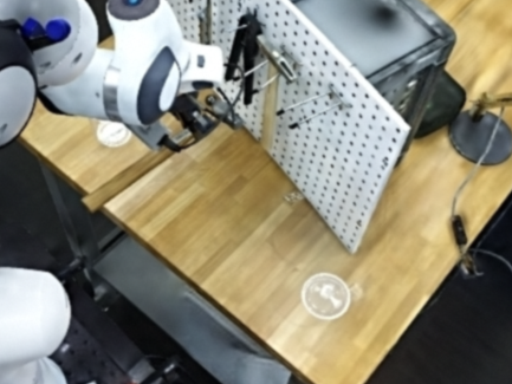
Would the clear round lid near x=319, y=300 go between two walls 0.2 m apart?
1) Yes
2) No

1) Yes

